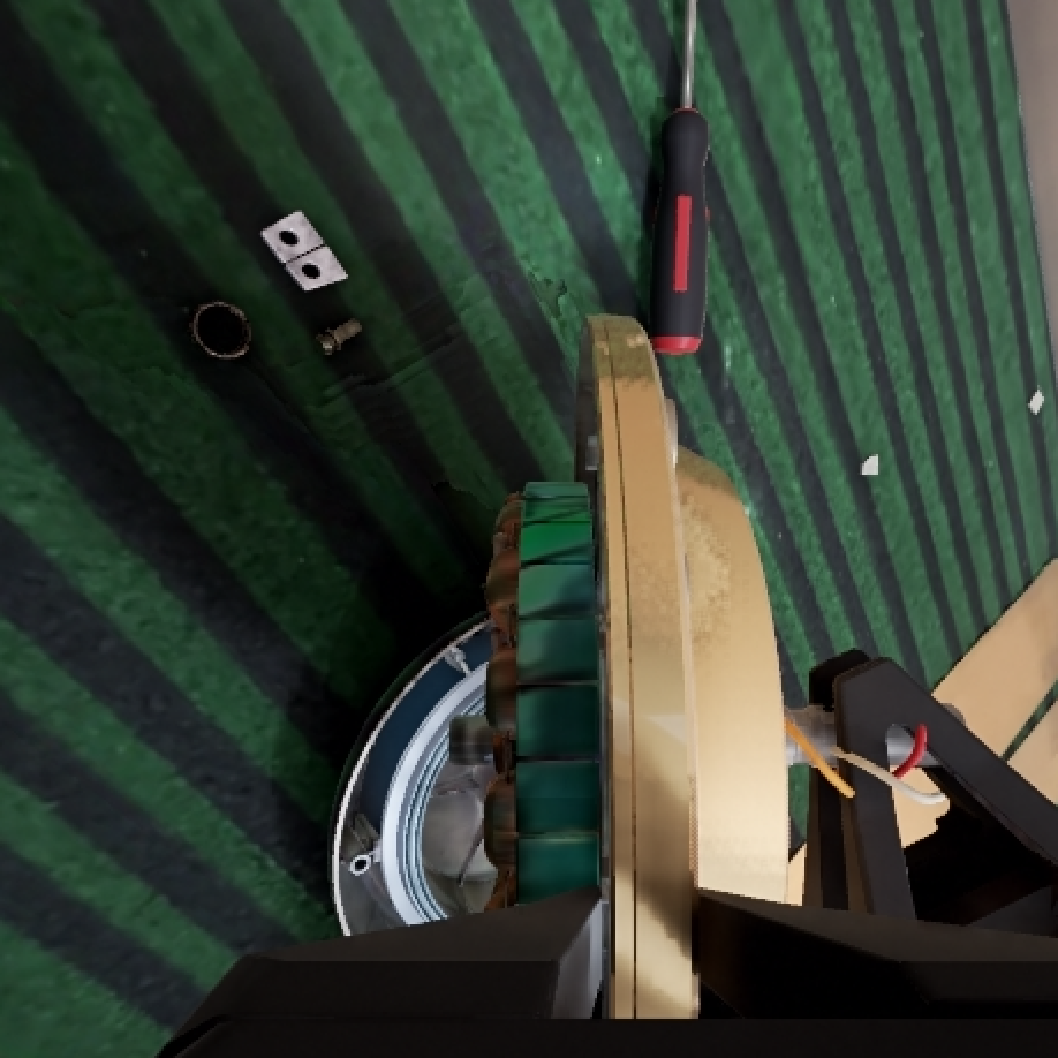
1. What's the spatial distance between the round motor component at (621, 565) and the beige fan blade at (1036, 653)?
0.733 m.
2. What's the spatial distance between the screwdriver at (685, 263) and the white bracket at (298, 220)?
0.169 m.
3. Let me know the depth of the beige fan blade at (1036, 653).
0.704 m.
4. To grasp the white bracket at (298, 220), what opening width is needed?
0.017 m.
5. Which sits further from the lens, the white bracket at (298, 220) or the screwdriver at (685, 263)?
The screwdriver.
